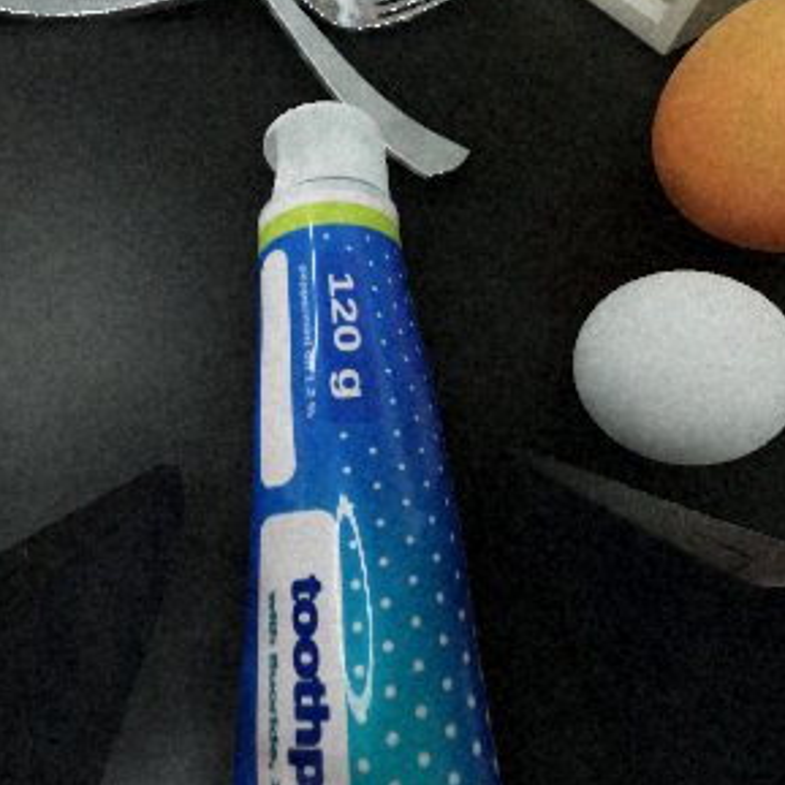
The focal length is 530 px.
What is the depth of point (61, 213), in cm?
14.9
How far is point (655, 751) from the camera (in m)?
0.07
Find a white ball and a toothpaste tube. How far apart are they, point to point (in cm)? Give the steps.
White ball: pixel (685, 359), depth: about 9.4 cm
Toothpaste tube: pixel (373, 615), depth: about 8.2 cm
Difference across the image: about 6.8 cm
Depth difference = 9.4 - 8.2 = 1.2 cm
Straight-line distance = sqrt(difference across the image^2 + depth difference^2) = sqrt(6.8^2 + 1.2^2) = 6.9 cm
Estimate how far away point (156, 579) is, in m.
0.09
